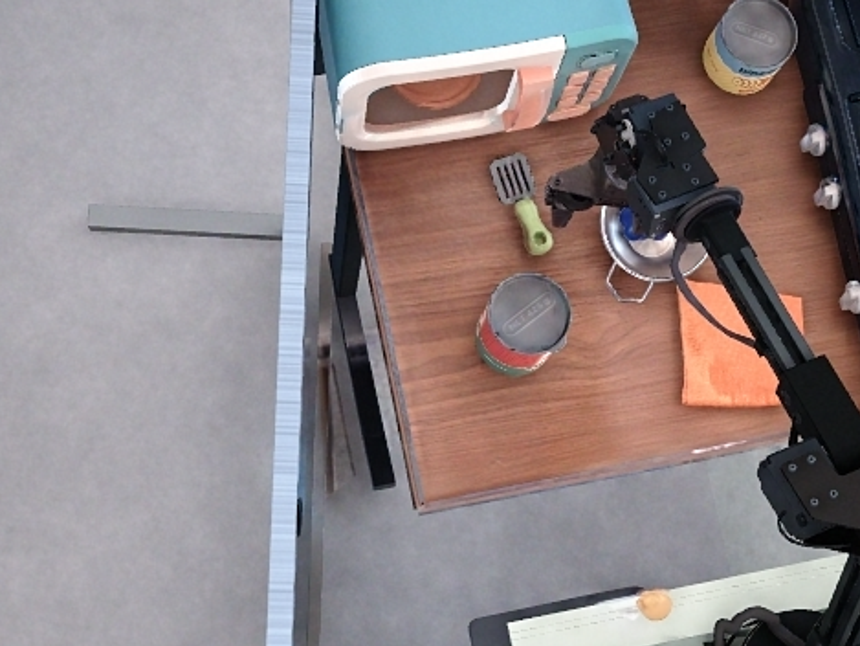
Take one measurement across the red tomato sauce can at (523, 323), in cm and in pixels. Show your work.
Real span ~ 6.7 cm
Edges: (486, 305), (564, 344)
Span in pixels = sqrt((564 - 486)**2 + (344 - 305)**2) = 87 px
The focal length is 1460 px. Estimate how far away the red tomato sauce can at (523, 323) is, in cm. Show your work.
Depth = focal length * real span / span in pixels = 1460 * 6.7 / 87 = 112.4 cm
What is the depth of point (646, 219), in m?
0.906
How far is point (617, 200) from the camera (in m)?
1.040
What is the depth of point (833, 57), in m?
1.221
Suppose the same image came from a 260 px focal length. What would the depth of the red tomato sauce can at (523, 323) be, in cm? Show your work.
Depth = focal length * real span / span in pixels = 260 * 6.7 / 87 = 20.0 cm
